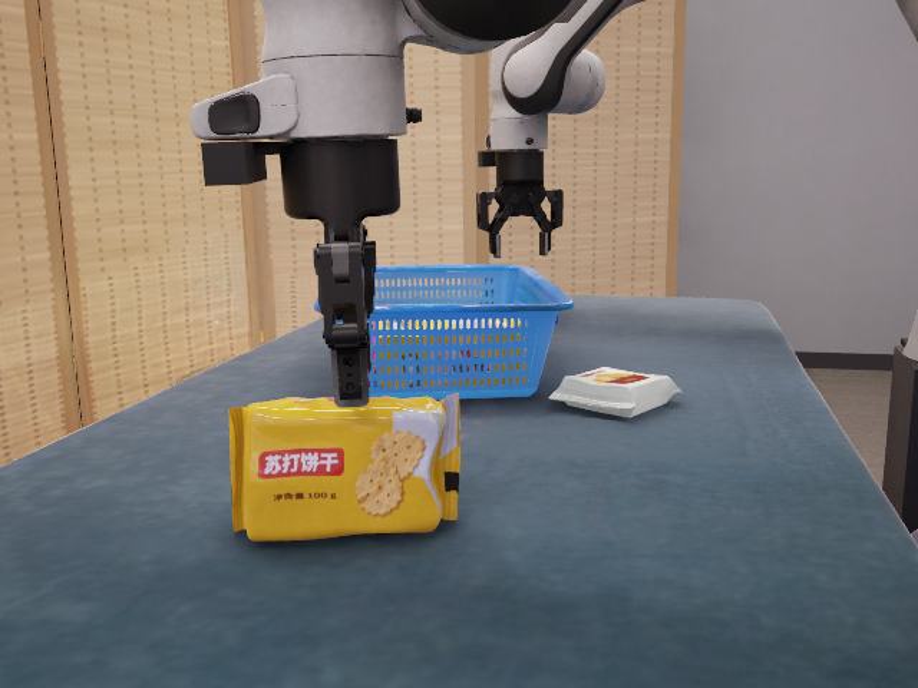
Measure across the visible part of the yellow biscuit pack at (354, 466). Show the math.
True size ~ 15.6 cm
Opposite edges: (231, 470), (460, 463)
Size in the image = sqrt((460 - 231)**2 + (470 - 463)**2) = 229 px
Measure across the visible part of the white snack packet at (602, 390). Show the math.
True size ~ 11.1 cm
Opposite edges: (560, 384), (668, 400)
Size in the image = sqrt((668 - 560)**2 + (400 - 384)**2) = 109 px
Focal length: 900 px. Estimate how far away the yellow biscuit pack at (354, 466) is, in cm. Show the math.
Distance from the camera = focal length * true size / size in the image = 900 * 15.6 / 229 = 61.3 cm
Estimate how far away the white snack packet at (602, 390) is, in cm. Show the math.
Distance from the camera = focal length * true size / size in the image = 900 * 11.1 / 109 = 91.7 cm
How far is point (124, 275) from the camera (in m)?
1.73
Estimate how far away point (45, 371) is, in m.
1.58
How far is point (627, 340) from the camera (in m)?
1.24
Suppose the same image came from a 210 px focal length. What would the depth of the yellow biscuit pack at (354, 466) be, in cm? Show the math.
Distance from the camera = focal length * true size / size in the image = 210 * 15.6 / 229 = 14.3 cm
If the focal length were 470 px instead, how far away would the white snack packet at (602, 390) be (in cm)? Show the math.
Distance from the camera = focal length * true size / size in the image = 470 * 11.1 / 109 = 47.9 cm
